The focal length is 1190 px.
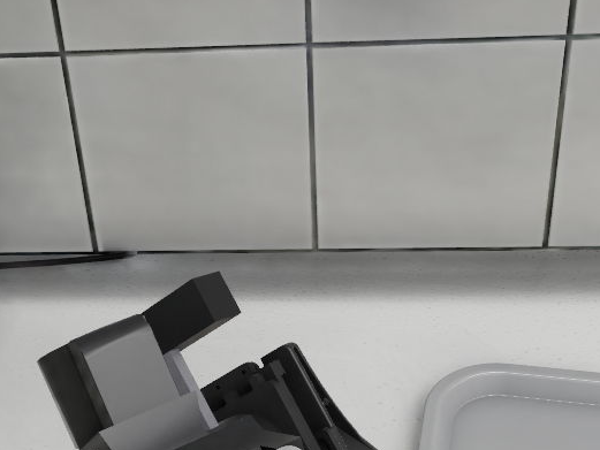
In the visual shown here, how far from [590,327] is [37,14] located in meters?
0.513

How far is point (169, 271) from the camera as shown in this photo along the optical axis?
41.96 inches

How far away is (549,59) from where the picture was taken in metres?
0.969

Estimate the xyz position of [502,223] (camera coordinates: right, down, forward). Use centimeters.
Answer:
(17.6, 0.0, 105.8)

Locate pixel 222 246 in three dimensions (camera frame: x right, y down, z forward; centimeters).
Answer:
(-7.0, 2.0, 108.1)

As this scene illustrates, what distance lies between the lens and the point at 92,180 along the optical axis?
1.044m

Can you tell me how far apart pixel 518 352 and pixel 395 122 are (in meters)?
0.214

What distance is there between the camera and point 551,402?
2.970ft

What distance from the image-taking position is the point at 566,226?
3.468ft

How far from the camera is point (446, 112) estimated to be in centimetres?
99.8

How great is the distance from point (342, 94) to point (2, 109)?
11.34 inches

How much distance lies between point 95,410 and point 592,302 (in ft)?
1.894

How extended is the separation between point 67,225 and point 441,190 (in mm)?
335

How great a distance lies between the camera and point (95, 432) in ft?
1.784

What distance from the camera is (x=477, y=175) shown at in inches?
40.58

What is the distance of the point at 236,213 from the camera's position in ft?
3.477

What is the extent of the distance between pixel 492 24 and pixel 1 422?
493 mm

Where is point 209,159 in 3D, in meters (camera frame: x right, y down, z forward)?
(-0.079, -0.057, 1.029)
